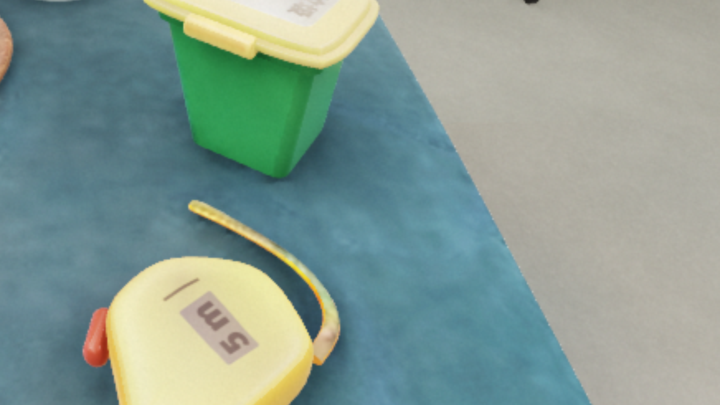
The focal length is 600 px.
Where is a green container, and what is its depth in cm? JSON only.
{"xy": [273, 14], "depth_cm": 25.3}
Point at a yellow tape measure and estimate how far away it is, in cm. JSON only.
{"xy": [215, 324], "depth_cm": 20.6}
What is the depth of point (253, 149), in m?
0.300
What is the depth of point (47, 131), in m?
0.308
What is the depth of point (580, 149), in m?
1.588
